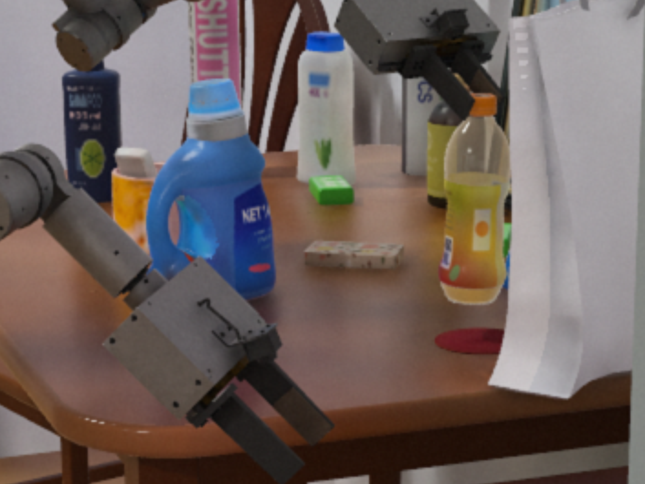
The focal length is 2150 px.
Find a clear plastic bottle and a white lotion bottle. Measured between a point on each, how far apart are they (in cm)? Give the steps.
Clear plastic bottle: at (475, 232), depth ~ 218.0 cm
White lotion bottle: at (329, 121), depth ~ 292.2 cm
Offset in the image plane ~ 21.6 cm
Depth offset = 292.2 - 218.0 = 74.2 cm
Distance = sqrt(offset in the image plane**2 + depth offset**2) = sqrt(21.6**2 + 74.2**2) = 77.3 cm
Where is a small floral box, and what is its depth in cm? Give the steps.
Location: (326, 258)
Edge pixels: (305, 253), (403, 257)
Size in the image = sqrt((403 - 305)**2 + (257 - 253)**2) = 98 px
Actual size ~ 11.5 cm
Depth = focal length * actual size / size in the image = 2150 * 11.5 / 98 = 252.3 cm
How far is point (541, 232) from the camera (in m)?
2.00
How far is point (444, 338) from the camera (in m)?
2.22
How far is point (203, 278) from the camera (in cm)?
172.1
